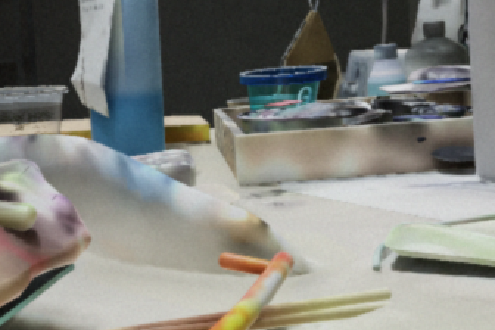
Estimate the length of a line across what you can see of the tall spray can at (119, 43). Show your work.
True size ≈ 6.7 cm
Endpoints: (81, 45), (159, 41)
Apparent size = √((159 − 81)² + (45 − 41)²) = 78 px
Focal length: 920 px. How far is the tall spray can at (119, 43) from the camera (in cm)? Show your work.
Distance = focal length × true size / apparent size = 920 × 6.7 / 78 = 79.0 cm
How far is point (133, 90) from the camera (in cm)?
78.8
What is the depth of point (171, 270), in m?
0.40
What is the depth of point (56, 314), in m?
0.35
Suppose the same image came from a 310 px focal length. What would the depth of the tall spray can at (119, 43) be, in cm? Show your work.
Distance = focal length × true size / apparent size = 310 × 6.7 / 78 = 26.6 cm
